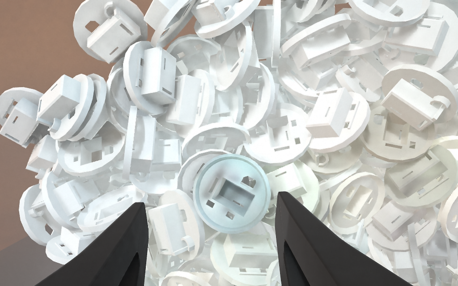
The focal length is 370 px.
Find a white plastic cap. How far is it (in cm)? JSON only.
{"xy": [223, 173], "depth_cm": 15.8}
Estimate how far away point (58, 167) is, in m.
0.180
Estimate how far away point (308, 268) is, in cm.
7.9
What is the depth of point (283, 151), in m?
0.169
